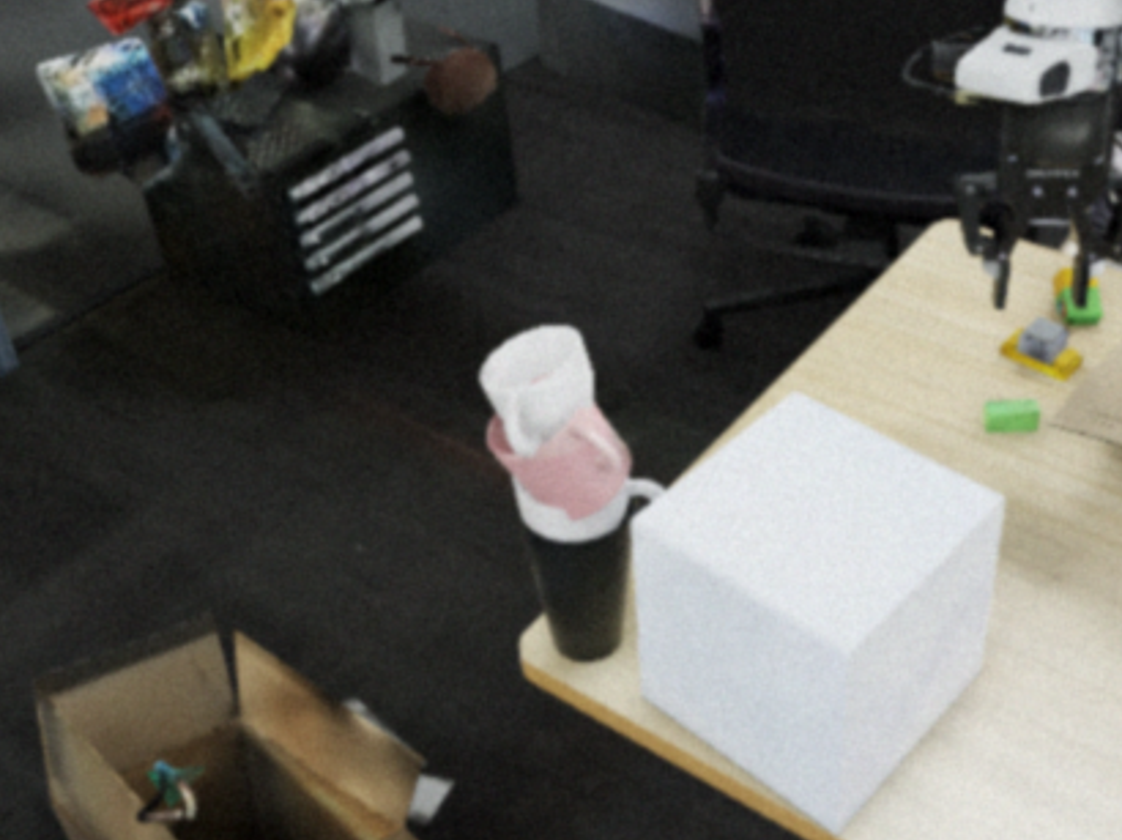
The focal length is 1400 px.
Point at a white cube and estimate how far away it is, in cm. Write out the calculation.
Position in the image: (841, 537)
Edge pixels: (702, 741), (910, 450)
Apparent span = sqrt((910 - 702)**2 + (741 - 450)**2) = 358 px
Physical span ~ 22.8 cm
Depth = focal length * physical span / apparent span = 1400 * 22.8 / 358 = 89.2 cm
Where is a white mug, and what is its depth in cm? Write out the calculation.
Position in the image: (535, 348)
Edge pixels: (495, 410), (590, 364)
Apparent span = sqrt((590 - 495)**2 + (410 - 364)**2) = 106 px
Physical span ~ 6.2 cm
Depth = focal length * physical span / apparent span = 1400 * 6.2 / 106 = 81.9 cm
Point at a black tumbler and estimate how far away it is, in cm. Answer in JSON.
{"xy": [567, 584], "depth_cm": 89.9}
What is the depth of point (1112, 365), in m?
1.074
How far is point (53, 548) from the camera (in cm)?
224.9
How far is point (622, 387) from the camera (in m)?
2.576
